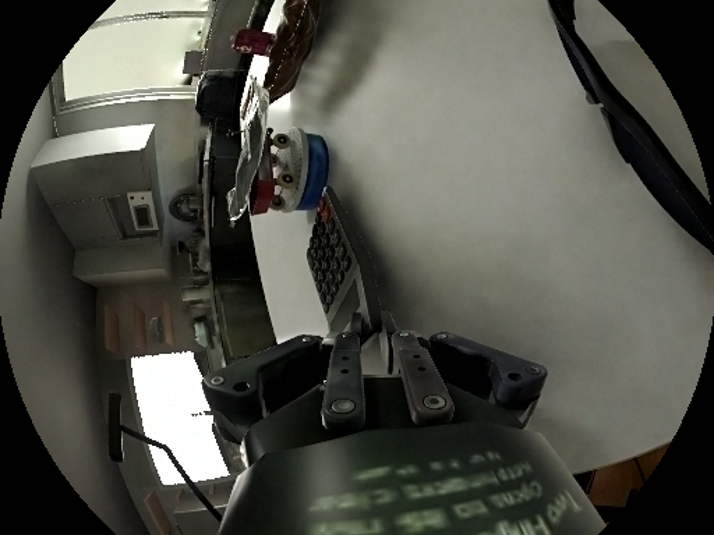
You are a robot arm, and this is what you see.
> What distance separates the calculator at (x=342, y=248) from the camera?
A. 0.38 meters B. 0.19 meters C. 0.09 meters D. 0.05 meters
B
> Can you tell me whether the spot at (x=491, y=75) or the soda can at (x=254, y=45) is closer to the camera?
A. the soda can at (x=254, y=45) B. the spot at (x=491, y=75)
B
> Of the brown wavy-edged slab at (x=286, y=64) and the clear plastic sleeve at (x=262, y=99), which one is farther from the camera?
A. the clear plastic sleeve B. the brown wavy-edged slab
B
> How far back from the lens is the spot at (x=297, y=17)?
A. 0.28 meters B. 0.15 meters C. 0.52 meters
A
